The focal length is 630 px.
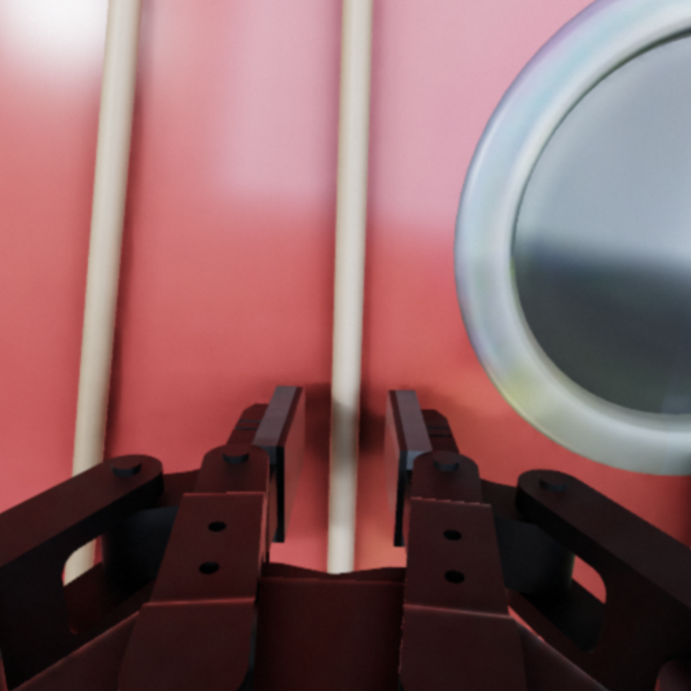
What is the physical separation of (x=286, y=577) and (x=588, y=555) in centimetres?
4.6

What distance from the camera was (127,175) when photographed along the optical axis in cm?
14.7

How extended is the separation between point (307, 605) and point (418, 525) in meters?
0.019

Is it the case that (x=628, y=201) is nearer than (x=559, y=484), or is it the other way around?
(x=559, y=484)

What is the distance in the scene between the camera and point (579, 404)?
163mm

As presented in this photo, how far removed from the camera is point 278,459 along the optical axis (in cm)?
12.4

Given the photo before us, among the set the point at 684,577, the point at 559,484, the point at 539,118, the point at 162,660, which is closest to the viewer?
the point at 162,660

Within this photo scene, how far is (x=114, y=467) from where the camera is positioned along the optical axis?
0.354 feet

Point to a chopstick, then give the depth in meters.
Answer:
(341,463), 0.163 meters

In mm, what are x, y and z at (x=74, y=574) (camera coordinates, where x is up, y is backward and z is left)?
(-64, -176, 76)

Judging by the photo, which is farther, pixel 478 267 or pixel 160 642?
pixel 478 267

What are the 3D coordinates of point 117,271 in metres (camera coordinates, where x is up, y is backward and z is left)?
(0.018, -0.153, 0.055)

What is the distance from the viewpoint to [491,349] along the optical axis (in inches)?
6.24

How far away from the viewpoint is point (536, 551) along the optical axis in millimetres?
107

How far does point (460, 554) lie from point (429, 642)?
0.064ft

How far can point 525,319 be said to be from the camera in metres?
0.160

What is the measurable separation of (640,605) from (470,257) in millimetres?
88

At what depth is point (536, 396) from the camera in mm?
162
